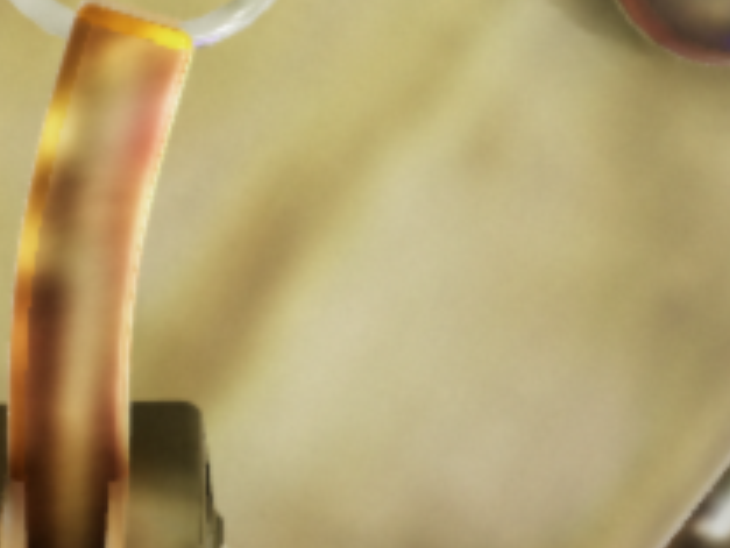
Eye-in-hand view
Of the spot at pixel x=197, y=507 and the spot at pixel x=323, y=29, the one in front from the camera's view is the spot at pixel x=197, y=507.
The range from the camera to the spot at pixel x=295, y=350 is 0.221m.
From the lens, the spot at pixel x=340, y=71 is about 0.218m away.
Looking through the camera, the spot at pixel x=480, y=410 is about 0.224m away.
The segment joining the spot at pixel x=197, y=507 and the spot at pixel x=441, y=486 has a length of 0.067m.
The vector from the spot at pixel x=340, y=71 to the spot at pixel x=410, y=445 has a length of 0.040m.
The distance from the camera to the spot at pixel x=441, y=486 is 0.225m.
